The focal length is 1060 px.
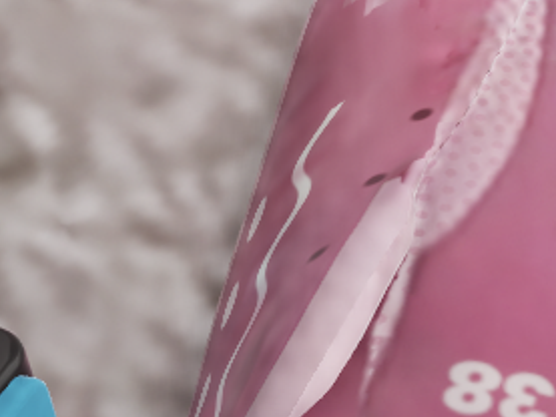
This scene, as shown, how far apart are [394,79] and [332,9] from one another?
54 millimetres

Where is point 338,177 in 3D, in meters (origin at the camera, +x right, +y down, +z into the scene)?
(0.010, -0.005, 0.182)

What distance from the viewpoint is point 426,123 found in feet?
0.566

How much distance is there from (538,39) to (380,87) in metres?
0.029

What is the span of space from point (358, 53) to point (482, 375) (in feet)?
0.292

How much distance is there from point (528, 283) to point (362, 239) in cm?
2.4

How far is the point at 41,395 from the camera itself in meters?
0.128

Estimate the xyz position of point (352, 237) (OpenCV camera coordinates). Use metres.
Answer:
(0.011, 0.004, 0.151)

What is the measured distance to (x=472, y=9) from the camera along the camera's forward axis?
0.192 meters

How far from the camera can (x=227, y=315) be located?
21.4 cm

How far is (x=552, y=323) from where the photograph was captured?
0.473 ft

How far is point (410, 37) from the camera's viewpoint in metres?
0.197

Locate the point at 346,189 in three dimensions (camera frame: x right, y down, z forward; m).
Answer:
(0.011, -0.003, 0.175)

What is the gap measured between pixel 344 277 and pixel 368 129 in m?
0.048

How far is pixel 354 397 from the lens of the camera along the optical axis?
138 millimetres

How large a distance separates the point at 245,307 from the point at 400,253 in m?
0.054

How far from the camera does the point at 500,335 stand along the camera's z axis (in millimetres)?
142

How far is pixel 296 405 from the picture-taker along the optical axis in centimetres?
13.9
